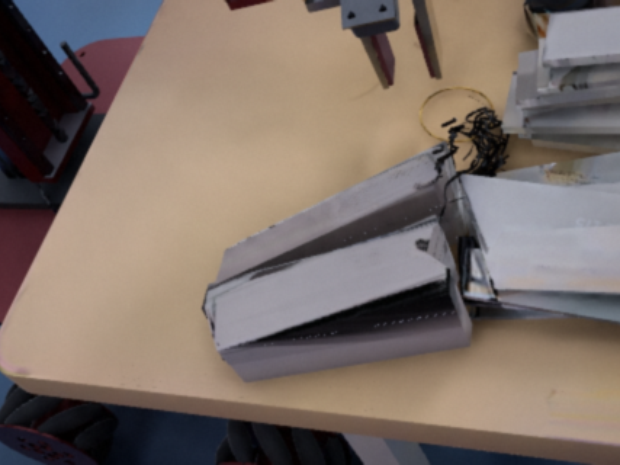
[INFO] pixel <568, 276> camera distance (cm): 41.9
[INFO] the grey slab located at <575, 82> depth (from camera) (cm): 46.1
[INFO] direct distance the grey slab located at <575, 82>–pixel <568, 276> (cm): 11.0
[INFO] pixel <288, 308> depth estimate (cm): 44.4
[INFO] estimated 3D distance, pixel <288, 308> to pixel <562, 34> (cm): 20.7
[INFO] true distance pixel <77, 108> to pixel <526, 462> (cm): 79.5
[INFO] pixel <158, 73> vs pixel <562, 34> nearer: pixel <562, 34>
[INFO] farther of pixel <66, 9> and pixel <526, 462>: pixel <66, 9>
